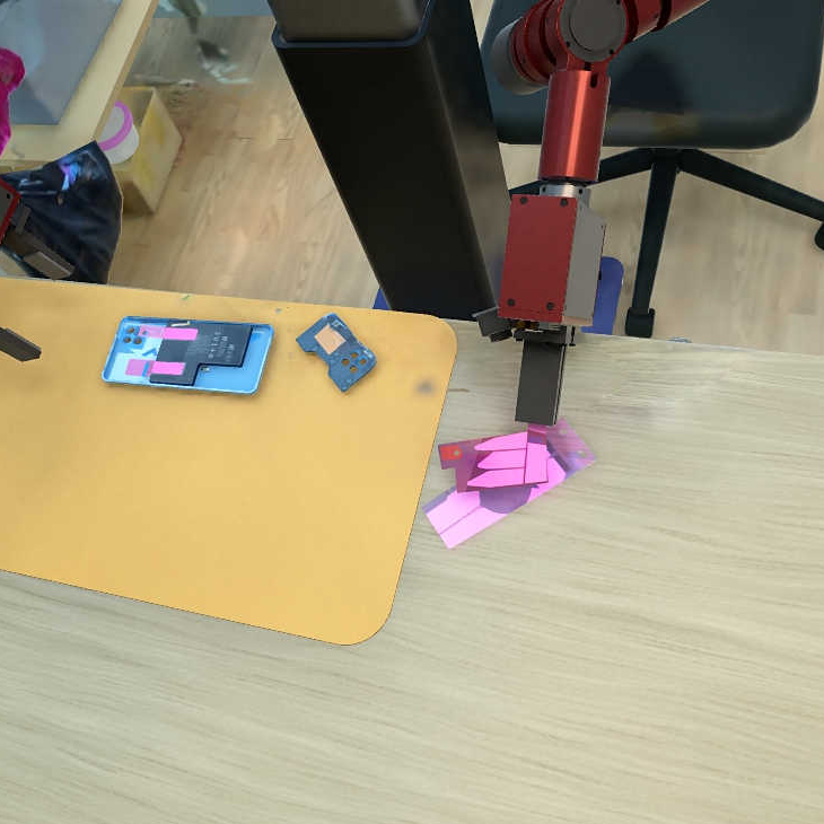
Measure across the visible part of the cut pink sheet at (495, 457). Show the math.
Real size ~ 8.3 cm
Opposite edges: (441, 464), (546, 452)
Size in the image = sqrt((546 - 441)**2 + (464 - 452)**2) = 106 px
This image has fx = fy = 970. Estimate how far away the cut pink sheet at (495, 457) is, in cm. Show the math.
Distance from the camera = focal length * real size / size in the image = 970 * 8.3 / 106 = 76.0 cm
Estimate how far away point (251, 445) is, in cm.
84.8
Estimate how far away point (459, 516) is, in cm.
76.5
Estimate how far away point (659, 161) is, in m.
1.594
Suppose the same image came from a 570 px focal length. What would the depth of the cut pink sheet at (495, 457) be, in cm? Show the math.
Distance from the camera = focal length * real size / size in the image = 570 * 8.3 / 106 = 44.6 cm
